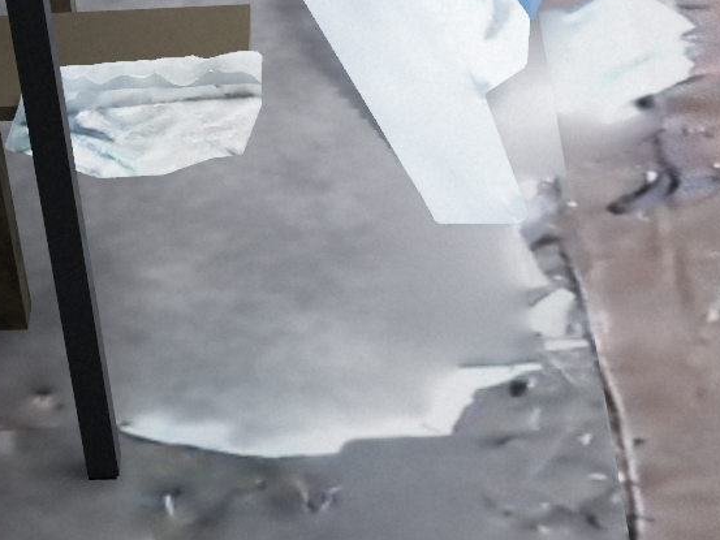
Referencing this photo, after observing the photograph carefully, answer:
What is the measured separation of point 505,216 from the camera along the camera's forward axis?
3.445 meters

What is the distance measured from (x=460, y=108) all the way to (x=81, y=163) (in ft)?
3.203

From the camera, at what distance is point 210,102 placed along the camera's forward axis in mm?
2801

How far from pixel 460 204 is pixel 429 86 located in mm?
278

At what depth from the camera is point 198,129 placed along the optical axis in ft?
9.196

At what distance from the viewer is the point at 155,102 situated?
2.802 metres

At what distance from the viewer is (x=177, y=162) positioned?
281.7cm

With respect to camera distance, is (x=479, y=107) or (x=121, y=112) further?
(x=479, y=107)

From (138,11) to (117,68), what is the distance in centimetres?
23.2

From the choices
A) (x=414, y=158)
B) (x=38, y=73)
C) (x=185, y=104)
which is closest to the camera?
(x=38, y=73)

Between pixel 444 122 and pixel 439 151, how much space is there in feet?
0.215

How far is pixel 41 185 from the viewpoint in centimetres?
266.5

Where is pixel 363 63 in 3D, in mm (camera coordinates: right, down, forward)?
(7, -367, 3710)

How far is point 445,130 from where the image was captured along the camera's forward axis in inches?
141.04

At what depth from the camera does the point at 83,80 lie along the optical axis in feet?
9.247

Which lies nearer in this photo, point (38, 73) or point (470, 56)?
point (38, 73)

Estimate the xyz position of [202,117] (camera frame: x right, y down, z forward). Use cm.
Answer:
(-21.1, -20.4, 280.0)
